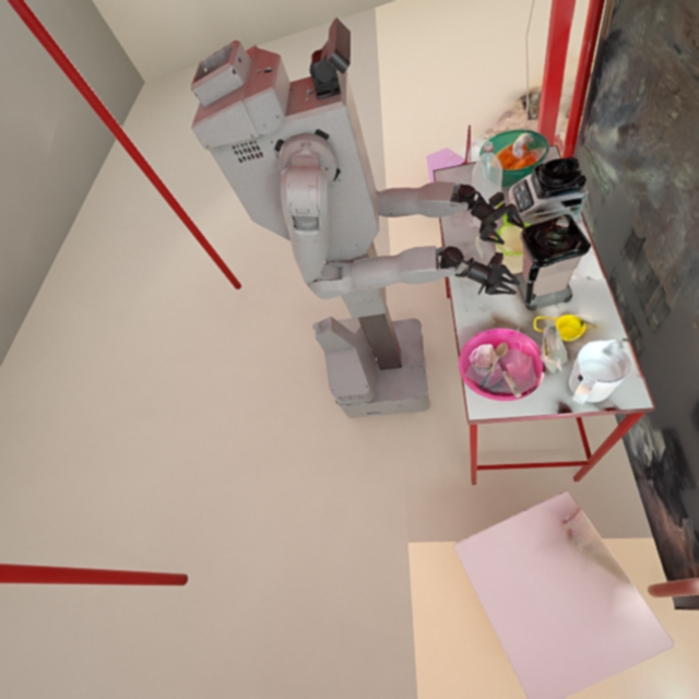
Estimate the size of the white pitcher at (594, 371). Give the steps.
True size ≈ 18.9 cm
Edge pixels: (573, 393), (621, 345)
Size in the image = √((621 - 573)² + (393 - 345)²) = 68 px
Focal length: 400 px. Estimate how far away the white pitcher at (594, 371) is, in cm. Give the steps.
Distance from the camera = focal length · true size / size in the image = 400 · 18.9 / 68 = 111.2 cm
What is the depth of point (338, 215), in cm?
125.6
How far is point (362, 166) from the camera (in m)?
1.116
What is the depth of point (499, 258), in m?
1.156
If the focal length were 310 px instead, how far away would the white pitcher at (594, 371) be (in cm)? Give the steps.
Distance from the camera = focal length · true size / size in the image = 310 · 18.9 / 68 = 86.2 cm
